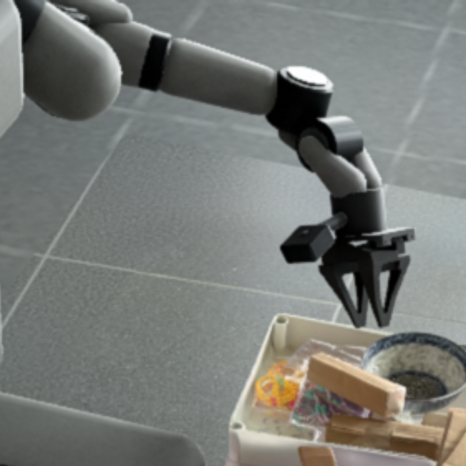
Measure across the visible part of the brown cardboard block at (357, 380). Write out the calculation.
True size ≈ 3.3 cm
Endpoints: (349, 399), (362, 370)
Size in the image = √((362 − 349)² + (399 − 370)²) = 32 px
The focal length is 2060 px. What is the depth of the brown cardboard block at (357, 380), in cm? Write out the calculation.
Distance from the camera = focal length × true size / size in the image = 2060 × 3.3 / 32 = 212.4 cm
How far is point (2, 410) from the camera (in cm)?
219.3
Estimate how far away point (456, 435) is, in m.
2.008
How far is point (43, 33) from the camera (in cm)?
187.9
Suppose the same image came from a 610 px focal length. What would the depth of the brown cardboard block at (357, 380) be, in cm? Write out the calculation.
Distance from the camera = focal length × true size / size in the image = 610 × 3.3 / 32 = 62.9 cm
